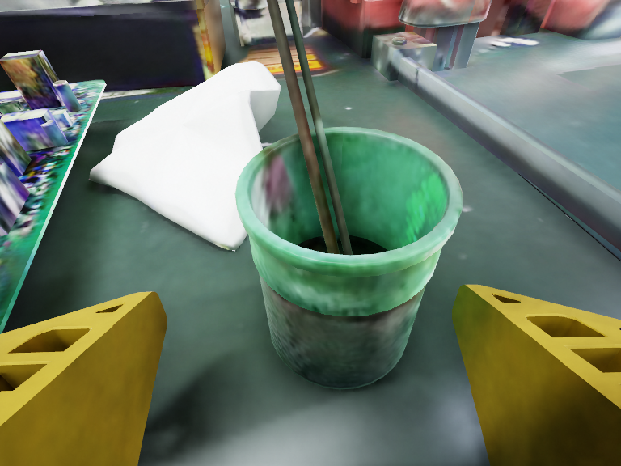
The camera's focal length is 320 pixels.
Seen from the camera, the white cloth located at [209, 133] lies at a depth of 19.6 centimeters.
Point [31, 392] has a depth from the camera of 5.0 centimeters.
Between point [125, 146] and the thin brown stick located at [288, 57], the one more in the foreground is the thin brown stick located at [288, 57].
